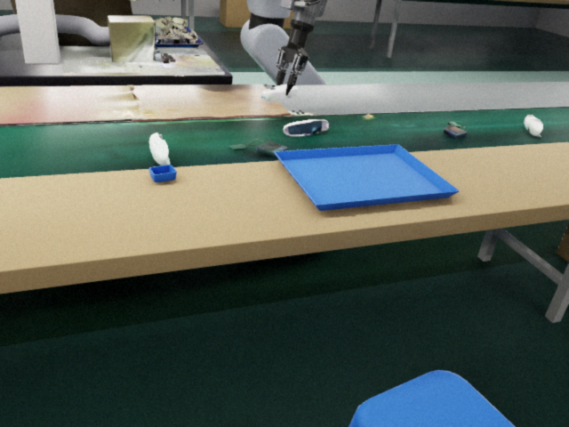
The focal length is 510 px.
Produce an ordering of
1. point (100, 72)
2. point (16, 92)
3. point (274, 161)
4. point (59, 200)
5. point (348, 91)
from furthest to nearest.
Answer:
1. point (348, 91)
2. point (100, 72)
3. point (16, 92)
4. point (274, 161)
5. point (59, 200)

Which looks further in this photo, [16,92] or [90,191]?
[16,92]

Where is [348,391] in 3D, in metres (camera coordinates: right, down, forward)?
(0.190, 0.524, 1.507)

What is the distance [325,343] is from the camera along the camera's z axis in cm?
167.0

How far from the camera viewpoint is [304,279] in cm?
195.5

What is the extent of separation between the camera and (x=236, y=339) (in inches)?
64.97

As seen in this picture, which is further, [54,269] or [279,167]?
[279,167]

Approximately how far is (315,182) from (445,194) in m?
0.28

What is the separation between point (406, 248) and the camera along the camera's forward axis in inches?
87.10

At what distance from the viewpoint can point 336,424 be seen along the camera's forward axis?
1.40 meters

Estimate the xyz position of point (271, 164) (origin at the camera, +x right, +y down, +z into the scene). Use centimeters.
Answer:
(-3.0, -11.5, 119.1)

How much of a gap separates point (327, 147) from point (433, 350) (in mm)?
810

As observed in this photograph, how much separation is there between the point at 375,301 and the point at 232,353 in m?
0.58

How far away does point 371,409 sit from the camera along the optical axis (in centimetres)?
90.4

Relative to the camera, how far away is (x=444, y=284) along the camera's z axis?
2.01 meters

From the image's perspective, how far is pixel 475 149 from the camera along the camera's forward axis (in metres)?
1.40

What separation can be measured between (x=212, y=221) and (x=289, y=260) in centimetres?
113.2

